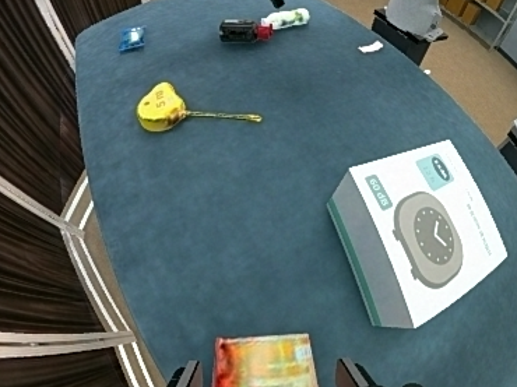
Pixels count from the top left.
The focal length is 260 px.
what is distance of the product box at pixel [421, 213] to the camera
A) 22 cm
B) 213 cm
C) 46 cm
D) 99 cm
A
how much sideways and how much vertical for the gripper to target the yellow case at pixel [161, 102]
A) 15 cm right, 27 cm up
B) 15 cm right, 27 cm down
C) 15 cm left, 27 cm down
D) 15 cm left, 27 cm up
D
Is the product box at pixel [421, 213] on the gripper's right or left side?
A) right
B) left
A
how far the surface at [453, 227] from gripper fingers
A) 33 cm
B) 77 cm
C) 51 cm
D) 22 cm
D
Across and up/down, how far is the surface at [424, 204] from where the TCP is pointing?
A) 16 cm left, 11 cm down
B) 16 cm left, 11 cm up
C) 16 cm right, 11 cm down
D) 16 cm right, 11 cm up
D
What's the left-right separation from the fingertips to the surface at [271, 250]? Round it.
1 cm right.
